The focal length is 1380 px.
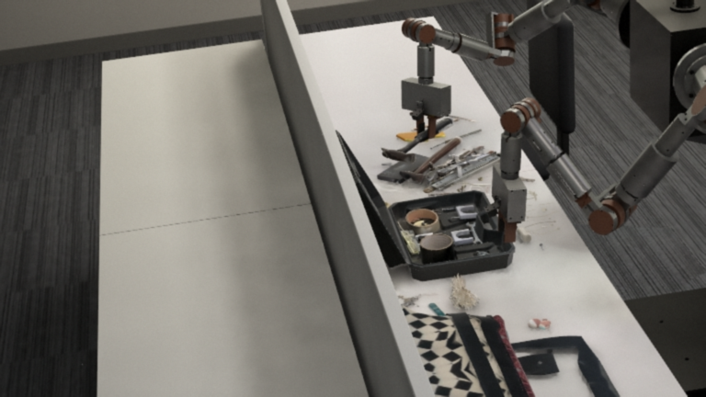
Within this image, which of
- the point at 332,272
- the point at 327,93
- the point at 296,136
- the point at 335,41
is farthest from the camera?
the point at 335,41

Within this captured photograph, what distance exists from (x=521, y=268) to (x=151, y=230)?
1047mm

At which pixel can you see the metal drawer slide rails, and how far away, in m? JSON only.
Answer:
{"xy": [441, 182], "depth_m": 3.876}

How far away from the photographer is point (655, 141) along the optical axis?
3.051m

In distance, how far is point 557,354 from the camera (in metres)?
3.074

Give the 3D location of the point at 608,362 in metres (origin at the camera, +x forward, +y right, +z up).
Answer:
(3.028, 0.562, -0.361)

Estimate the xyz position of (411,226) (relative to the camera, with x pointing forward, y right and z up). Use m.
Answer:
(3.618, 0.154, -0.074)

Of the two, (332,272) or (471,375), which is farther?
(332,272)

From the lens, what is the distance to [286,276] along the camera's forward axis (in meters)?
3.497

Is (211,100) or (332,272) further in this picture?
(211,100)

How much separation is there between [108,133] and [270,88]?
22.85 inches

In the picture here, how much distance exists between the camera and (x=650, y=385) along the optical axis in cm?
293.7

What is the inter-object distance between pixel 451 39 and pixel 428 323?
106.8 centimetres

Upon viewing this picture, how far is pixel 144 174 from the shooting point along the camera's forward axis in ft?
13.531

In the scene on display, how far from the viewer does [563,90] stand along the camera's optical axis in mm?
4478

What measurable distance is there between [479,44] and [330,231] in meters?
0.759

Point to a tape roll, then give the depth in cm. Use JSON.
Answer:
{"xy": [424, 230], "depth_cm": 360.7}

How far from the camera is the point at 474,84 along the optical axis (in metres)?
4.531

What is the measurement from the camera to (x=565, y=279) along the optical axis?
335.9 centimetres
